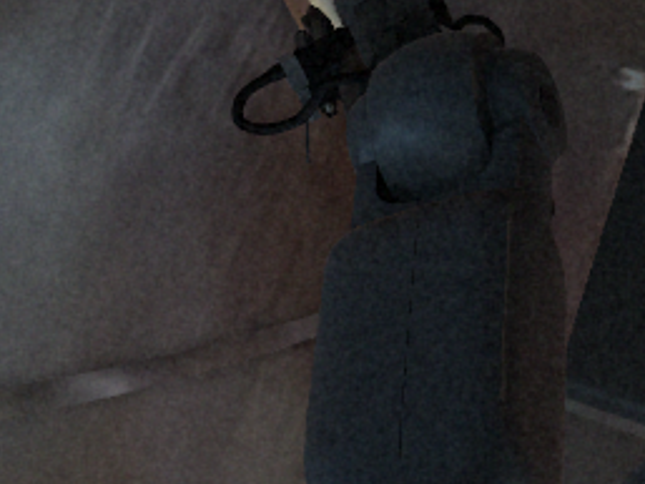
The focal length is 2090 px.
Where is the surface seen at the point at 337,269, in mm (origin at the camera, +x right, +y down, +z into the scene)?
(7, 12, 928)

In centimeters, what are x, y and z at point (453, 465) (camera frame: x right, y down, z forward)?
(5.2, 8.9, 83.0)

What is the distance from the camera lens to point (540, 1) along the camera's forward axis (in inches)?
50.98

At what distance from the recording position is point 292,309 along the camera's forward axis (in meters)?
1.275

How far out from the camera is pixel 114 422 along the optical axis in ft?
4.162

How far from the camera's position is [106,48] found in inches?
50.79

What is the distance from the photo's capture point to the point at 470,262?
2.917 feet

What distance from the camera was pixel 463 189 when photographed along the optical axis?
945mm

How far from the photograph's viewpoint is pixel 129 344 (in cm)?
127.3

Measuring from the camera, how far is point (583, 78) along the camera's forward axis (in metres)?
1.292

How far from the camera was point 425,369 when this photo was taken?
33.93 inches
